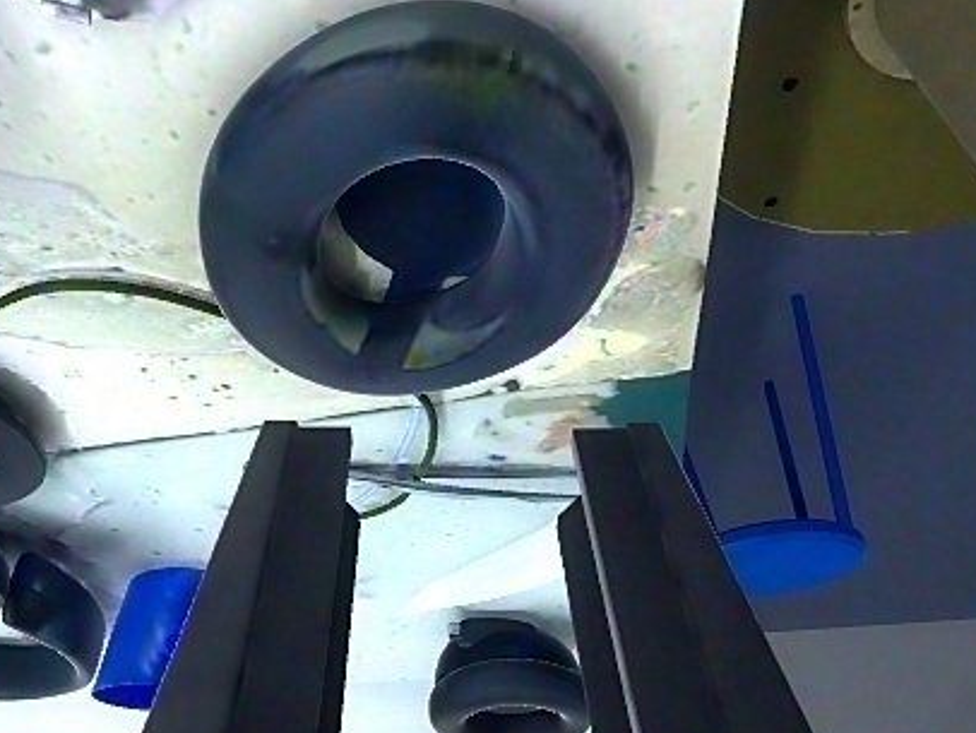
Question: Width of the dark ear cushion ring at (491, 188) greater than 10 centimetres? Write 1 for yes and 0 for no.
Answer: 0

